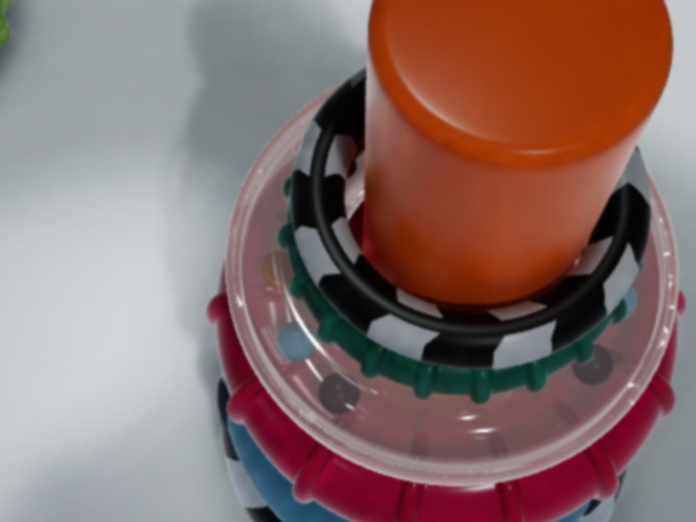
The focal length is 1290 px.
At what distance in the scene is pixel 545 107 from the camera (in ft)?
0.539

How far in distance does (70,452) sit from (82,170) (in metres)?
0.084

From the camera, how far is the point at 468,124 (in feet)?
0.537

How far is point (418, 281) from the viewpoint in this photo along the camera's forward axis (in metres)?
0.210

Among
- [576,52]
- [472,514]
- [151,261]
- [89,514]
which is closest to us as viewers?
[576,52]

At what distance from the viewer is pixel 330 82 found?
15.24 inches

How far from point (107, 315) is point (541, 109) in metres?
0.216

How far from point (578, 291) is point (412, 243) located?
2.9cm

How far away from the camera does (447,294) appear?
20.9cm

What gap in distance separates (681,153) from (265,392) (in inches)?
7.24

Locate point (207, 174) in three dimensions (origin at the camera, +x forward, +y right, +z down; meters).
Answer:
(0.374, -0.041, -0.025)

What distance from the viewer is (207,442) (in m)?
0.343

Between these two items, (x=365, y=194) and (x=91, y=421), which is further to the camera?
(x=91, y=421)

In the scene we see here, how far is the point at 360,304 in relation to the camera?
0.205 meters

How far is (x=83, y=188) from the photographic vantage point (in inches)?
14.64

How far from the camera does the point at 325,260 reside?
20.8 centimetres

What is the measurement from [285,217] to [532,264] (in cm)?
5.0

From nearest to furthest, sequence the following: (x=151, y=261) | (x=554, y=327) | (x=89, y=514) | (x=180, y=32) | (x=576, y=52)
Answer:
1. (x=576, y=52)
2. (x=554, y=327)
3. (x=89, y=514)
4. (x=151, y=261)
5. (x=180, y=32)

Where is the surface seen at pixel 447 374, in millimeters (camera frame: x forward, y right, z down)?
(212, 16, 19)

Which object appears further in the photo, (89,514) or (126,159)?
(126,159)

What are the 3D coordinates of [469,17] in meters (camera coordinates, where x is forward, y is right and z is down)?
(0.169, 0.016, -0.032)

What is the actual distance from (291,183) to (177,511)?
0.147 metres

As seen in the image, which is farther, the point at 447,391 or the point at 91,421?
the point at 91,421
